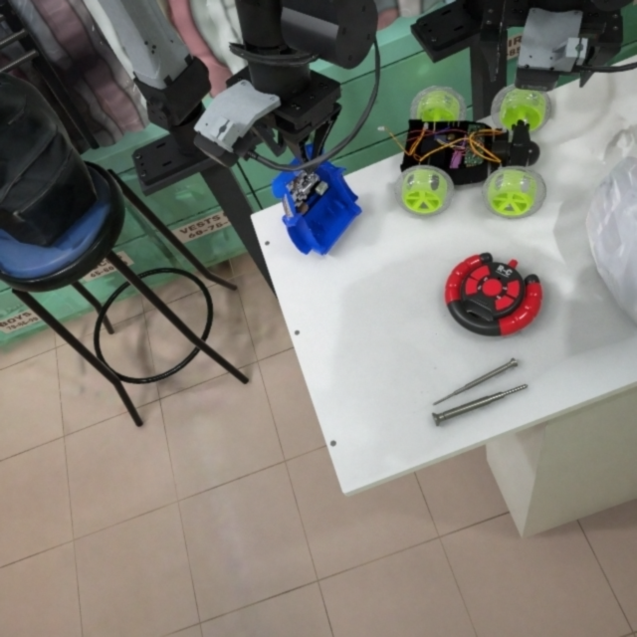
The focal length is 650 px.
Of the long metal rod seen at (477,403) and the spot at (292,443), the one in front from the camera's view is the long metal rod seen at (477,403).
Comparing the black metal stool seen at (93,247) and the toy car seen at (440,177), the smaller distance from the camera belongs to the toy car.
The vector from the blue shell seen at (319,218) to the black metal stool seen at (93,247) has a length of 65.6 cm.
